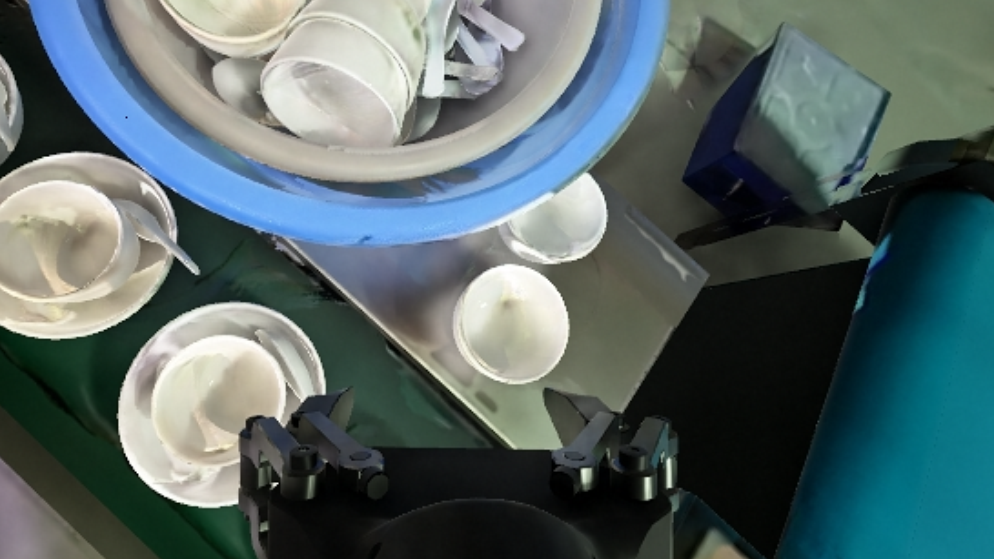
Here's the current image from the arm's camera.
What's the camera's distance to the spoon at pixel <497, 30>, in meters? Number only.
0.337
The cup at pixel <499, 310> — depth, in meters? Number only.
0.336
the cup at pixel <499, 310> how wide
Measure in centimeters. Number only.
7.3
